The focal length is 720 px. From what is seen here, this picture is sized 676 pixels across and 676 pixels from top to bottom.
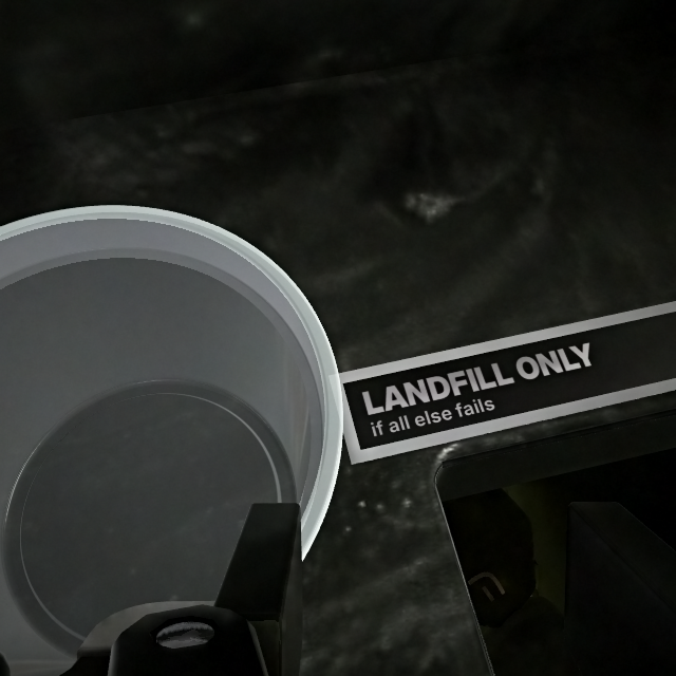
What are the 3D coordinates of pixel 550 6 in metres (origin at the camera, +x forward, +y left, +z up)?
(0.312, -0.093, 0.144)

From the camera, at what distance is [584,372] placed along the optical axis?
0.813ft

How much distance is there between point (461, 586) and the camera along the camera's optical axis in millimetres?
214

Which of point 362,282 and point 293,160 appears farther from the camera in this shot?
point 293,160

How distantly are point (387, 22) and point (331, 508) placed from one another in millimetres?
201

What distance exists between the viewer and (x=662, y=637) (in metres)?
0.072

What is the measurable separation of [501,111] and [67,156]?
0.183m

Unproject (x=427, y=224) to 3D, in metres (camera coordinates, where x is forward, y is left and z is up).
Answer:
(0.278, -0.035, 0.044)

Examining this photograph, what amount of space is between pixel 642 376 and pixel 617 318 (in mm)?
24

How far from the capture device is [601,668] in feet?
0.293

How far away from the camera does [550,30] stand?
323mm

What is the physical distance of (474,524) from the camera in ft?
2.236

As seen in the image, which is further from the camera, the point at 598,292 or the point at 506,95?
the point at 506,95

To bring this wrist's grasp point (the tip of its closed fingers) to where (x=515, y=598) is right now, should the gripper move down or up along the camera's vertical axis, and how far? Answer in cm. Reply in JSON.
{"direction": "down", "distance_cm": 20.3}

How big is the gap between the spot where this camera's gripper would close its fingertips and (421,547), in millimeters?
117

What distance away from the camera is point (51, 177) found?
0.289m

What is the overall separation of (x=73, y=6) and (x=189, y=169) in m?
0.070

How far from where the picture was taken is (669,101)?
1.021 feet

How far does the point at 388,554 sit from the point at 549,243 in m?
0.134

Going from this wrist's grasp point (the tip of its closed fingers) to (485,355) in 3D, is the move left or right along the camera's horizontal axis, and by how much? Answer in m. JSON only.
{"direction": "right", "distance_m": 0.038}

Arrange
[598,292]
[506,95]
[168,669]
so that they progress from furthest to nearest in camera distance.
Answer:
[506,95], [598,292], [168,669]

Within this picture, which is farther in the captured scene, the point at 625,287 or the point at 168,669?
the point at 625,287

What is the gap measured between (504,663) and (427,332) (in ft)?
1.465

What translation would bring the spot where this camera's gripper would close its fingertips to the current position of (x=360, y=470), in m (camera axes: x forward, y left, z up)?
(0.125, 0.006, -0.008)

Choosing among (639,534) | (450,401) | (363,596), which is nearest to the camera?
(639,534)

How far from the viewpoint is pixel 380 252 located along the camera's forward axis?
0.272m

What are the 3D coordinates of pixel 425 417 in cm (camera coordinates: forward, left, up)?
(23.9, -2.9, -2.7)
